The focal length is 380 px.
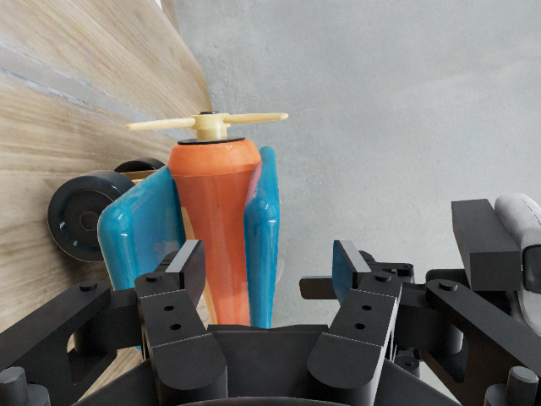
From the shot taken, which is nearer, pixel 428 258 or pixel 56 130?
pixel 56 130

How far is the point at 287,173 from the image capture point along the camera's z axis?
1.081m

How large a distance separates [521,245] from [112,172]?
266 mm

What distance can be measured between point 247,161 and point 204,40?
92.8 centimetres

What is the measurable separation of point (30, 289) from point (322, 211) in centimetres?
90.2

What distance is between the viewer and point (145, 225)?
0.214m

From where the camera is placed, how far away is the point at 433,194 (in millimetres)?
1067

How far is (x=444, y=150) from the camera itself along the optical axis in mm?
1062

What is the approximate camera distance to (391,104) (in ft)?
3.493

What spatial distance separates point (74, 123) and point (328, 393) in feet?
1.069

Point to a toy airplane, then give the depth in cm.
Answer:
(166, 214), 25.6 cm

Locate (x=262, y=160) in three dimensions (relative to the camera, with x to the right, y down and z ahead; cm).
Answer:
(-0.6, -3.3, 29.4)

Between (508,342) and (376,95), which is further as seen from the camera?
(376,95)

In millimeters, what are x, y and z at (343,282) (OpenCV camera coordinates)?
(28, 30, 143)

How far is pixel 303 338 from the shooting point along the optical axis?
0.295 feet

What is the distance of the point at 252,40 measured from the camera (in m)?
1.075

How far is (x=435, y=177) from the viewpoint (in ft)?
3.494

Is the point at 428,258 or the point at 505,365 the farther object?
the point at 428,258
